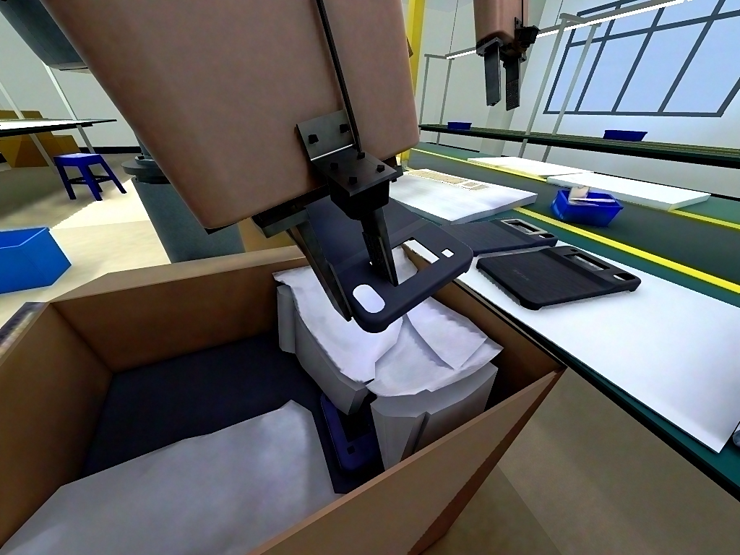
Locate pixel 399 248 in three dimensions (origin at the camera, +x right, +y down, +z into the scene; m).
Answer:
(0.066, -0.062, 0.545)

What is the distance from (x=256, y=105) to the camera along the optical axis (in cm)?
10.9

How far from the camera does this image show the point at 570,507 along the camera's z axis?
0.715 meters

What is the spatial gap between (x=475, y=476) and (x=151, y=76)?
55.0 cm

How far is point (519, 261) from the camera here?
0.404 m

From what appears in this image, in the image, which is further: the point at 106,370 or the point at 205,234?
the point at 205,234

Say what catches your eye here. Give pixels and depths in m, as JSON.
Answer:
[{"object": "brown carton", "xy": [415, 546], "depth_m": 0.513}, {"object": "black phone case", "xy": [530, 284], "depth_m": 0.349}, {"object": "white rectangular slab", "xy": [664, 200], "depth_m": 0.718}, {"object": "navy blue phone case", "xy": [477, 241], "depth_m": 0.466}]

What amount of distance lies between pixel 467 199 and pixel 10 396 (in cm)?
84.0

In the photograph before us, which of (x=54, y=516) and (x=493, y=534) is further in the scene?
(x=493, y=534)

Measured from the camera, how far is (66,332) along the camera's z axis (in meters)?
0.367

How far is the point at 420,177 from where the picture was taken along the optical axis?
88.5 cm

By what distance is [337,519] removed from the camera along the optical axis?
19.2 centimetres

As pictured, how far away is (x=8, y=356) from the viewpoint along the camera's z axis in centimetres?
27.6

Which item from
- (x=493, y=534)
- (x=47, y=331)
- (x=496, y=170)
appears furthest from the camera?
(x=496, y=170)

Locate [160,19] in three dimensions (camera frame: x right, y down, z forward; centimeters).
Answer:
(-7.3, -8.9, 8.6)

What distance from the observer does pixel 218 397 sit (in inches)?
16.17

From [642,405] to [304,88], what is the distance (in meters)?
0.355

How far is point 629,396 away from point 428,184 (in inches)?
27.77
